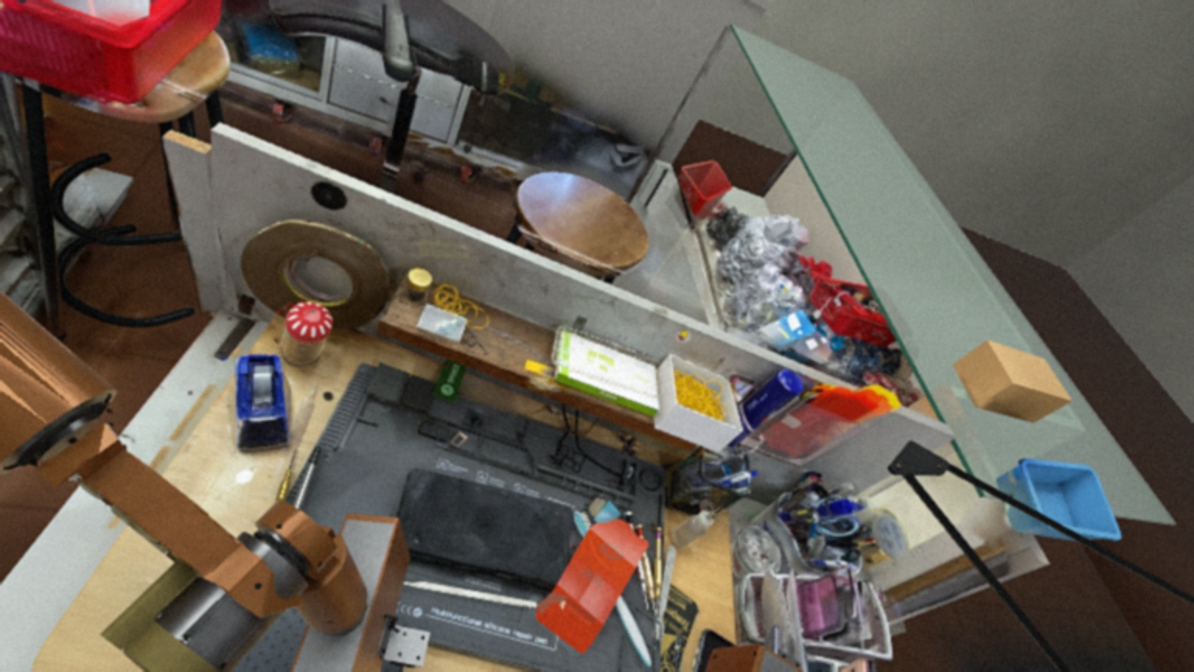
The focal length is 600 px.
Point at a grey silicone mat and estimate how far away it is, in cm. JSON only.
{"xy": [384, 397], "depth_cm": 76.8}
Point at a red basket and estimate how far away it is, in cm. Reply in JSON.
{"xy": [53, 49], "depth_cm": 89.1}
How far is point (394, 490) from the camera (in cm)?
70.2
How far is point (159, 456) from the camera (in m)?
0.690
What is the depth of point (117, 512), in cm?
30.6
